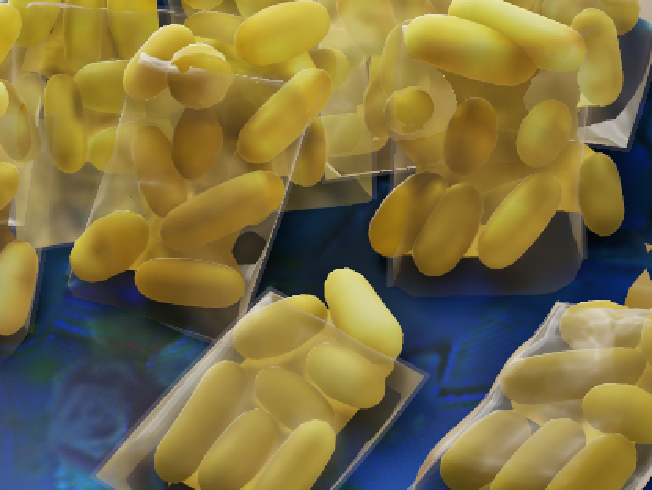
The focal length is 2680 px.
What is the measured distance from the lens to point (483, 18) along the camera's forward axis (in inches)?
30.11

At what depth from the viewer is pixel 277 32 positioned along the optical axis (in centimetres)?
77.7

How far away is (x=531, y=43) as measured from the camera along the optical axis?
2.500 feet

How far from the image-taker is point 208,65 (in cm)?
76.5

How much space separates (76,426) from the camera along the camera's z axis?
2.424ft
